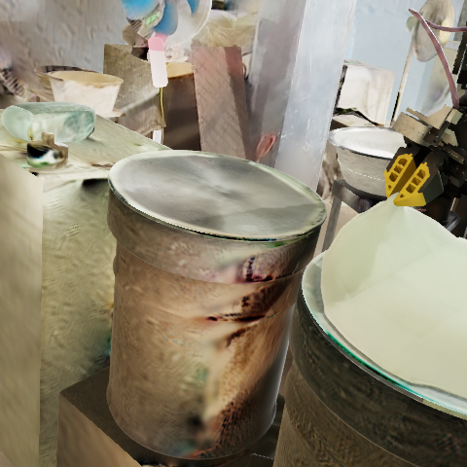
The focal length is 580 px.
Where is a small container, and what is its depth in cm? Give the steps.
Location: (39, 151)
Endpoints: (27, 150), (67, 150)
Size in the image = 67 - 27 = 40 px
True size ≈ 7.8 cm
Depth = focal length * true size / size in the image = 580 * 7.8 / 40 = 113.1 cm
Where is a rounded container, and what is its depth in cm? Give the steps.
Location: (18, 116)
Endpoints: (1, 121), (95, 121)
Size in the image = 95 - 1 = 94 px
True size ≈ 20.7 cm
Depth = focal length * true size / size in the image = 580 * 20.7 / 94 = 127.7 cm
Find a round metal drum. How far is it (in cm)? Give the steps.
Location: (244, 192)
Endpoints: (108, 174), (326, 217)
Size in the image = sqrt((326 - 108)^2 + (217 - 174)^2) = 222 px
True size ≈ 37.9 cm
Depth = focal length * true size / size in the image = 580 * 37.9 / 222 = 99.0 cm
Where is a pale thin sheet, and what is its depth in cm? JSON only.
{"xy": [437, 324], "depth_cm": 67.8}
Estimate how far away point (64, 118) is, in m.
1.317
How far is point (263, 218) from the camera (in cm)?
93.9
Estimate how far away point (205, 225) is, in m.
0.870
